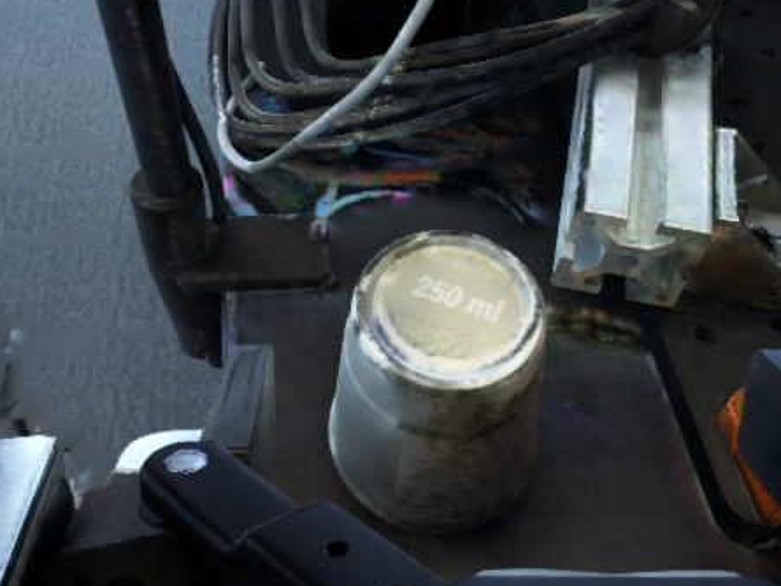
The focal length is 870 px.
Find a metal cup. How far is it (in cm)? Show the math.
Pixel: (436, 427)
Edges: (340, 364), (540, 398)
Size in pixels = √((540 - 340)² + (398 - 364)²) = 203 px
Real size ≈ 5.2 cm
Depth = focal length × real size / size in pixels = 870 × 5.2 / 203 = 22.3 cm
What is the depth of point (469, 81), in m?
0.298
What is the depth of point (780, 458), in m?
0.143
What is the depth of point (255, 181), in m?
0.335
